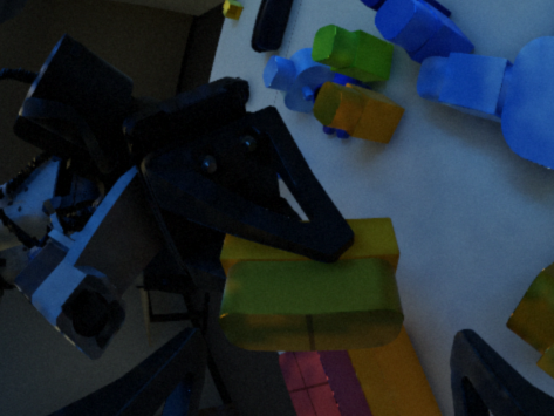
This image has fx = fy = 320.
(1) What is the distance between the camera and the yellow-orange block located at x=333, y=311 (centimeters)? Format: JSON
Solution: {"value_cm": 9.0}
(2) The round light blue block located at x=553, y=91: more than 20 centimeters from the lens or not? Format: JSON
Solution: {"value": false}
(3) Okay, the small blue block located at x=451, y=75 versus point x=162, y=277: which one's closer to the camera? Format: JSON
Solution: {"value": "small blue block located at x=451, y=75"}
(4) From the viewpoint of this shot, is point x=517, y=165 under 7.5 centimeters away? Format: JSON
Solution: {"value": false}
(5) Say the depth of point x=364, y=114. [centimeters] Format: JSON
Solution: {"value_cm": 20.4}
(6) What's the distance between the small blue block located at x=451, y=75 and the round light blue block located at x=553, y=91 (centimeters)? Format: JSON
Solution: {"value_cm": 6.1}
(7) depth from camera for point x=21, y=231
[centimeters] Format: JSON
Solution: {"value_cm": 15.0}
